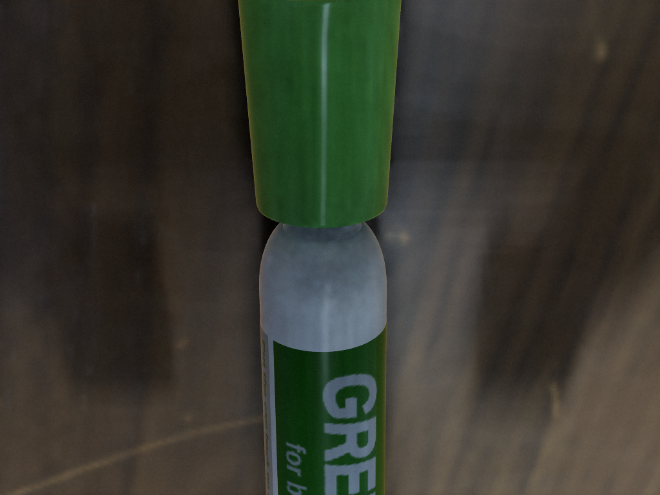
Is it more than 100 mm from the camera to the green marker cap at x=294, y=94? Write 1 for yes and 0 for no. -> 0
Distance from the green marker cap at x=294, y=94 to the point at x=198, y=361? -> Approximately 48 mm
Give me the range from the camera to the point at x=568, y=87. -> Approximately 95 mm
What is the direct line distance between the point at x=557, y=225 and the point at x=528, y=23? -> Approximately 27 mm
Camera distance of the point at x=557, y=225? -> Approximately 103 mm
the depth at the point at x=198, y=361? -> Approximately 111 mm
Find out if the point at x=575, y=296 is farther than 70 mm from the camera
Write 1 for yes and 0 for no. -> 1
